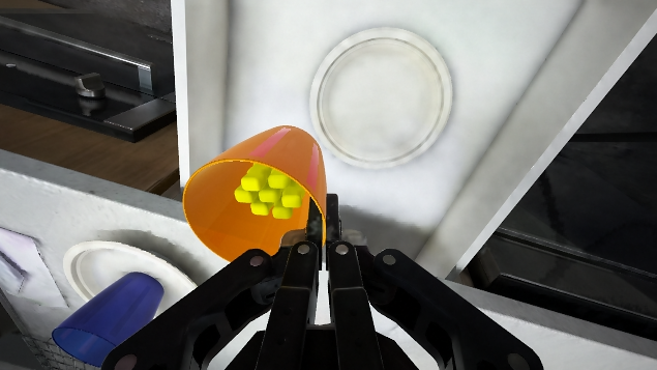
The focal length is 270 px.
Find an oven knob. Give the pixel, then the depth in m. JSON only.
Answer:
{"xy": [94, 88], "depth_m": 0.440}

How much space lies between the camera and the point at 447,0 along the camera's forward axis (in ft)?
0.96

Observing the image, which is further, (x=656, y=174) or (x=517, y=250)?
(x=656, y=174)

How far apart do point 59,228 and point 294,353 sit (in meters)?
0.40

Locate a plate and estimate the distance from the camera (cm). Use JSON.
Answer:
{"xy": [383, 122], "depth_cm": 37.1}

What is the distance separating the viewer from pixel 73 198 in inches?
11.73

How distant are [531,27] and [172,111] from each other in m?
0.53

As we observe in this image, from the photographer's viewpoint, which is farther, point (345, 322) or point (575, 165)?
point (575, 165)

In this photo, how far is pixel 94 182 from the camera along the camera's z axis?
30.8 cm

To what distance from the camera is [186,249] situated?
318mm

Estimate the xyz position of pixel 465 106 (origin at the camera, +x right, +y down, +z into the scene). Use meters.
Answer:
(0.175, -0.100, 0.348)

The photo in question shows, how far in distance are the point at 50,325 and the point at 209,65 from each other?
0.54m

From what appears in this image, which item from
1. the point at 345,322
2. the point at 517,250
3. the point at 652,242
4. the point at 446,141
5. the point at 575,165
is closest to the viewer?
the point at 345,322

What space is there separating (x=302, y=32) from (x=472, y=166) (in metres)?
0.29

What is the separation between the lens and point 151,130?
0.45 metres

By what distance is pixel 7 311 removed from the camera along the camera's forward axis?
0.46 meters

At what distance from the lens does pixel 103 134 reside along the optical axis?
1.364 ft

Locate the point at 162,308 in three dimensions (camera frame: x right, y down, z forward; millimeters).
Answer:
(-223, 166, 368)

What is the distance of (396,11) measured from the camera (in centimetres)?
30.5
